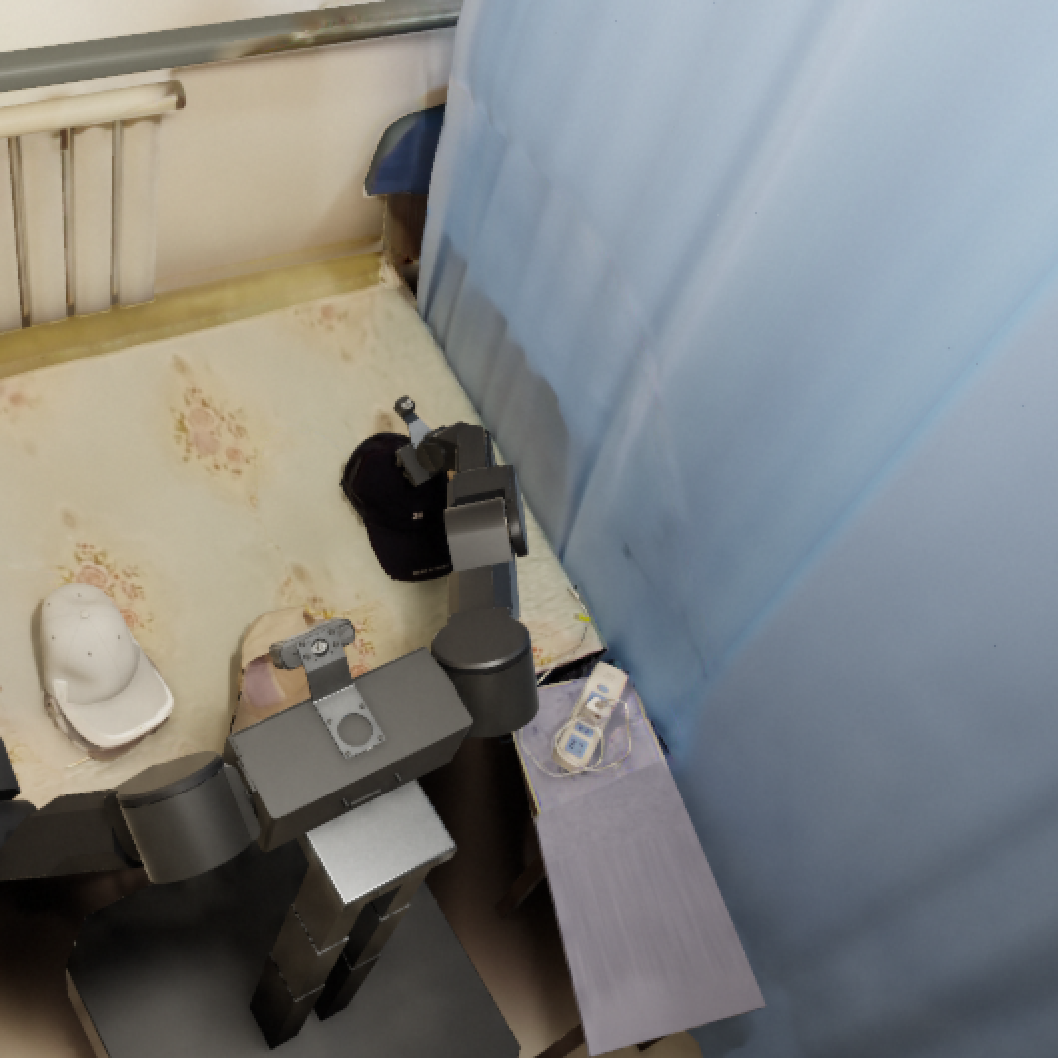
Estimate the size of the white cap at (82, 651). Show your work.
Real size ≈ 25.9 cm
Edges: (47, 596), (137, 736)
Size in pixels = √((137 − 47)² + (736 − 596)²) = 166 px
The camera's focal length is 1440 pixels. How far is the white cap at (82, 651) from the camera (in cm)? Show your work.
Distance = focal length × real size / size in pixels = 1440 × 25.9 / 166 = 224.7 cm
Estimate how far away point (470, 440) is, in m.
2.25
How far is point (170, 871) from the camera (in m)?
1.54
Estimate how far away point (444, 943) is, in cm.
252.7
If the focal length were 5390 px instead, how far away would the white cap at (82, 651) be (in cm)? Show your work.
Distance = focal length × real size / size in pixels = 5390 × 25.9 / 166 = 841.0 cm
